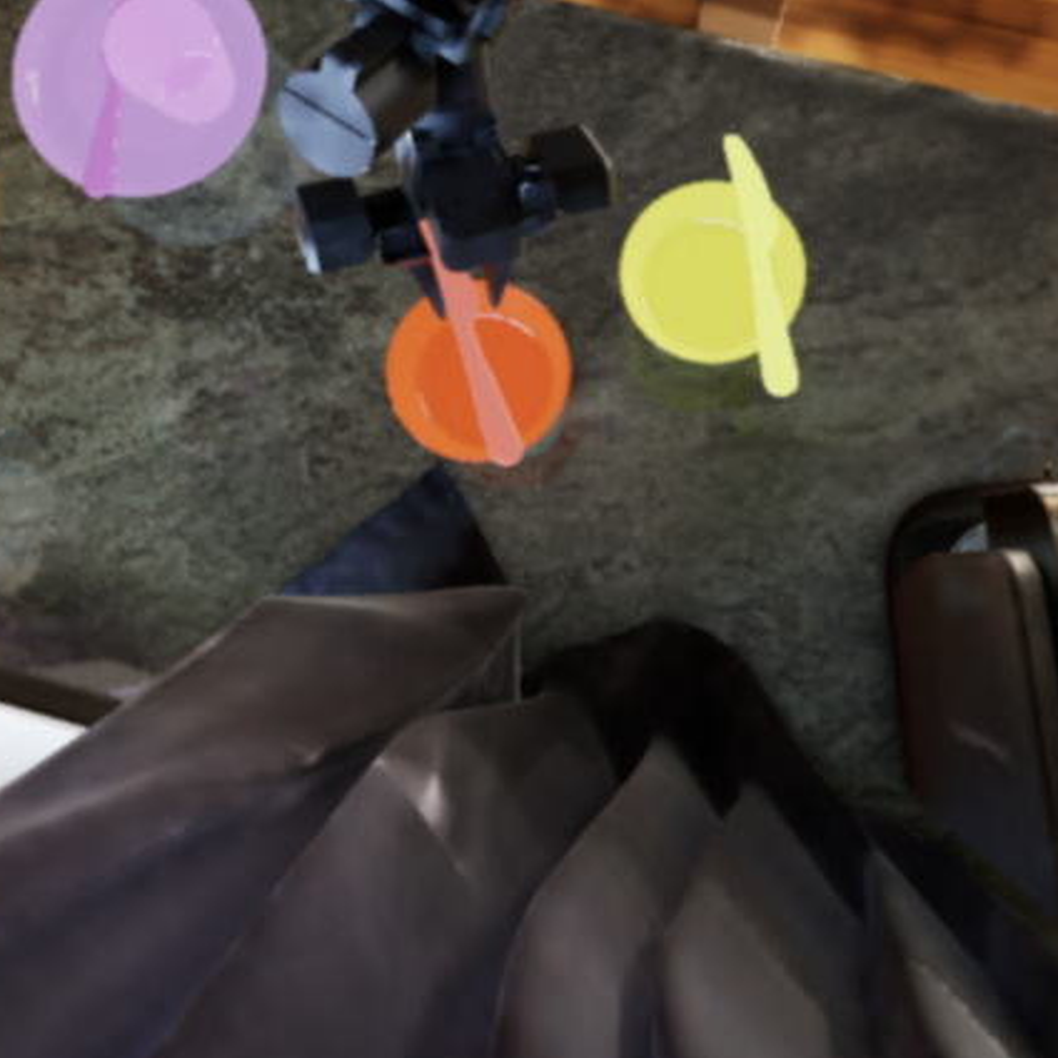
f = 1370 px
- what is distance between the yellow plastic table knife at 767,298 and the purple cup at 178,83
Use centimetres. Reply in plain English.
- Measured in 3D, the distance from the yellow plastic table knife at 767,298 to the purple cup at 178,83 is 46.2 centimeters.
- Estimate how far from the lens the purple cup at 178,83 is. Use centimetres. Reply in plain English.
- Seen from the camera, the purple cup at 178,83 lies at a depth of 100.3 centimeters.
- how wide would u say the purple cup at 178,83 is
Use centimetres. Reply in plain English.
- The estimated width of the purple cup at 178,83 is 9.5 centimeters.
